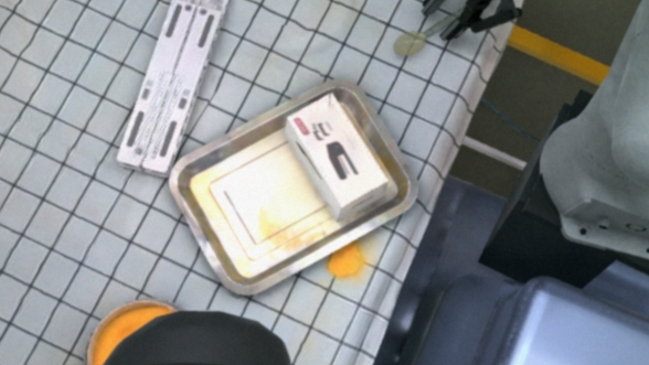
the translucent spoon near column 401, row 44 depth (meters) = 1.34
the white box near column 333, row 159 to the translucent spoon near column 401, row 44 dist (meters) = 0.20
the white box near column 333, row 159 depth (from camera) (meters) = 1.24
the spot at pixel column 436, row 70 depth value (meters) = 1.33
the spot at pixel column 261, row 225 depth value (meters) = 1.27
